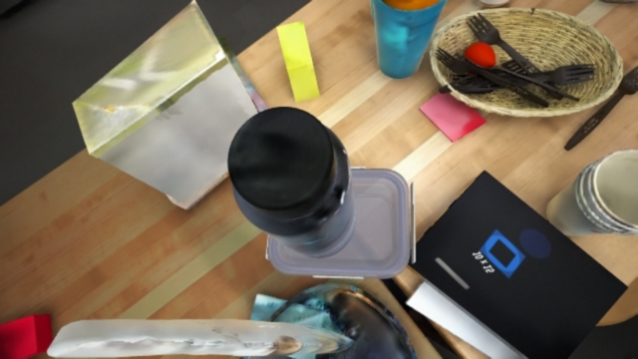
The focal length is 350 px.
Prompt: Guess how far the flat black box near (465, 252) is from the lens. (in centimeters)
Response: 39.3

Prompt: Guess how far the yellow wedge near (301, 66) is from the lens. (in centimeters)
Response: 50.3

Prompt: Guess how far point (212, 233) is from the lens. (in centimeters)
Response: 48.8

Prompt: Guess how far the dark fork near (458, 64) is from the lens. (in centimeters)
Response: 47.4

Prompt: Guess how far point (416, 284) is from the lens. (in centimeters)
Response: 43.9

Prompt: Guess how far the white box near (154, 128) is from the lens. (in centimeters)
Response: 33.3

Prompt: What depth would a depth sensor at the camera report for point (32, 222)? (in centimeters)
Response: 52.3

